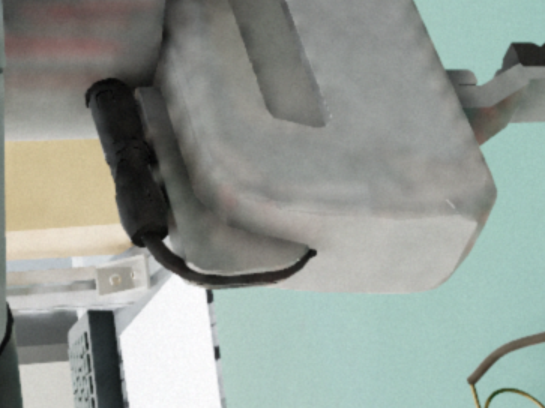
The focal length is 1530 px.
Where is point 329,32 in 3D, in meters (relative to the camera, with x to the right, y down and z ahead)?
(0.015, -0.044, 0.394)

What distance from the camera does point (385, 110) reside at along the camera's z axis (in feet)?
1.249

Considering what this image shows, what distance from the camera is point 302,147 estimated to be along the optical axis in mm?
365

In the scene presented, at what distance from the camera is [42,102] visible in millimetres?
381

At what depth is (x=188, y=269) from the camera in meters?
0.353

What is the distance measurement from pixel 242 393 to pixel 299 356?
109 mm

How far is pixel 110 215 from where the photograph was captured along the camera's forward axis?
3.672 feet

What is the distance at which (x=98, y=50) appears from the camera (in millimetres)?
374

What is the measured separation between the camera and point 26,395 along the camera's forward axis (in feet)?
7.632

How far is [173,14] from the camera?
0.384 metres

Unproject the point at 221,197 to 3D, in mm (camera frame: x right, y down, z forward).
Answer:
(-12, -2, 358)

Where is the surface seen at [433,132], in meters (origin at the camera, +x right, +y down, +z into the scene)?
(0.040, -0.018, 0.380)

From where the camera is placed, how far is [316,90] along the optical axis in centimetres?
38.1

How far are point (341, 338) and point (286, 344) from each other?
3.39 inches

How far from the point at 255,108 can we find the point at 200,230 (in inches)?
1.32
